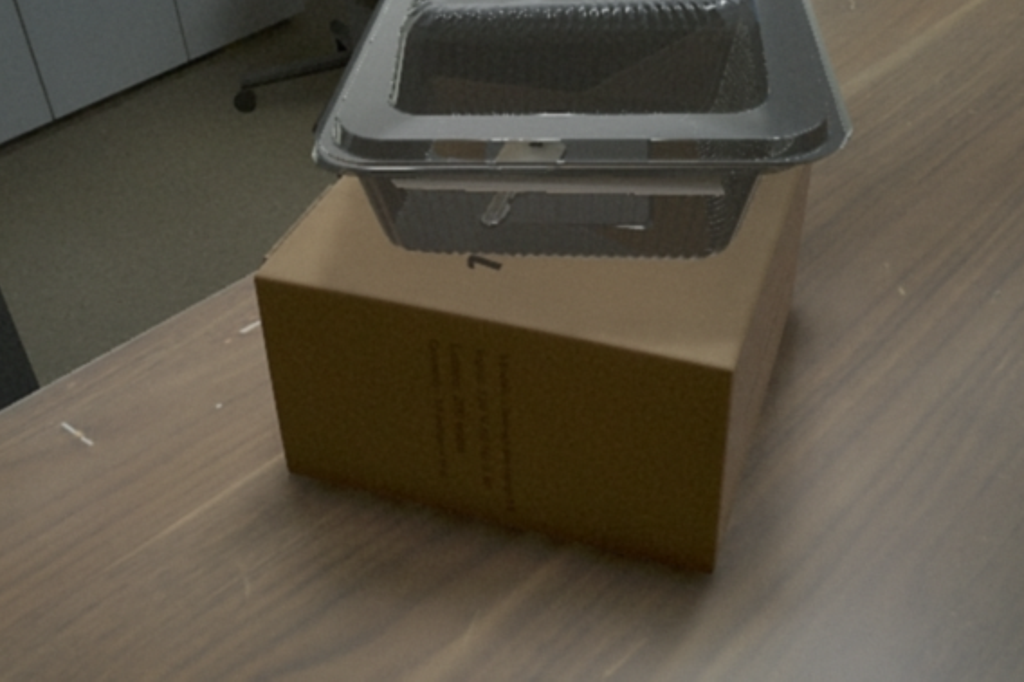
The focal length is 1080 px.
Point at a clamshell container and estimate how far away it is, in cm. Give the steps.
Location: (588, 69)
Opposite edges: (340, 81), (836, 81)
Apparent size = 836 - 340 = 496 px
Physical size ~ 14.8 cm
Distance = focal length * physical size / apparent size = 1080 * 14.8 / 496 = 32.2 cm
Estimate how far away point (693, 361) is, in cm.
29.2
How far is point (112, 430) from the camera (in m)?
0.425
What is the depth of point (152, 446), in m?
0.415
